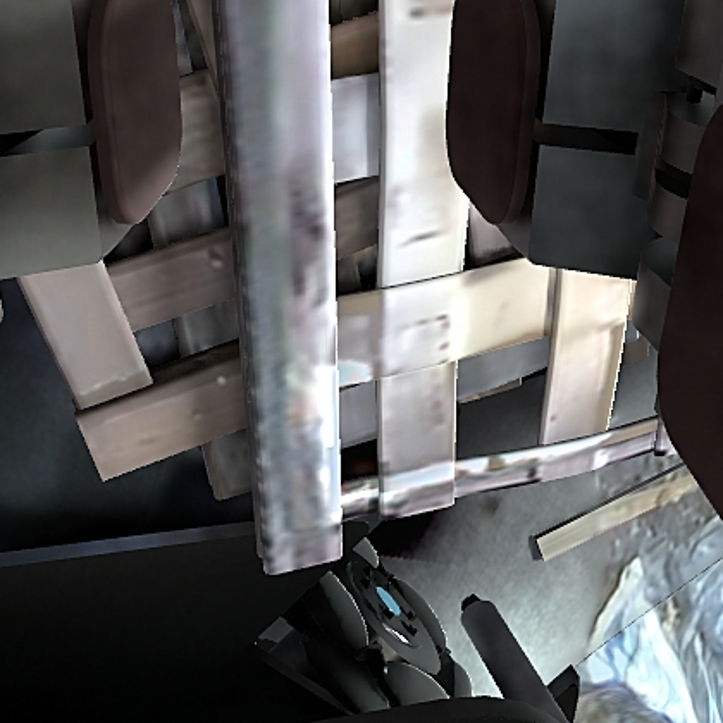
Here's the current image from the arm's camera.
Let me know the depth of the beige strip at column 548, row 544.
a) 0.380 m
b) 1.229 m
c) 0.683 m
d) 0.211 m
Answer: c
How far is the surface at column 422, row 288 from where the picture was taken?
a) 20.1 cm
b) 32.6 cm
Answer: b
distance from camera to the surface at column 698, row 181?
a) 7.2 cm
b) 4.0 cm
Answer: a
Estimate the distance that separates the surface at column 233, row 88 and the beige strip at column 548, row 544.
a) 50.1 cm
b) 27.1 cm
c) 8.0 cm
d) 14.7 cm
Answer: a
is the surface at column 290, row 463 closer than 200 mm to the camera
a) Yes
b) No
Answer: b
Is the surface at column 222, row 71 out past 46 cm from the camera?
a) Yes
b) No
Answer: b
